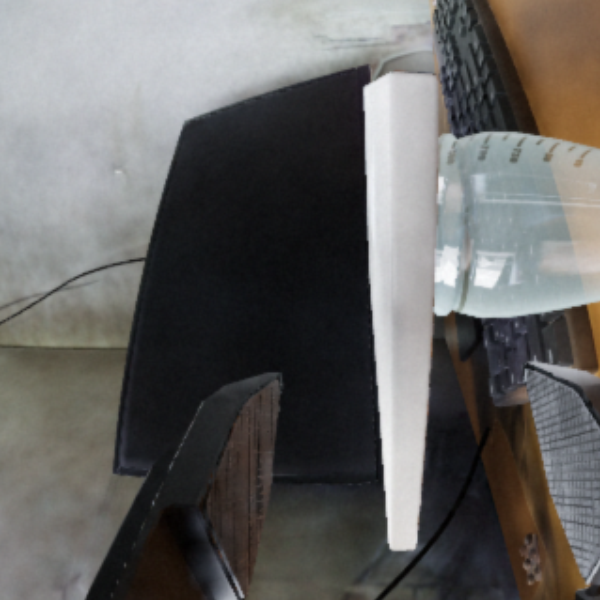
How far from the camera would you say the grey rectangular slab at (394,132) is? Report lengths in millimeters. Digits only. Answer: 57
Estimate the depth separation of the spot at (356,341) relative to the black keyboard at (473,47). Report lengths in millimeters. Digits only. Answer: 93
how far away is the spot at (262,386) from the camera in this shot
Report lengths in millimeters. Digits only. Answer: 93
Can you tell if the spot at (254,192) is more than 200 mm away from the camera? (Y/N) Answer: Y
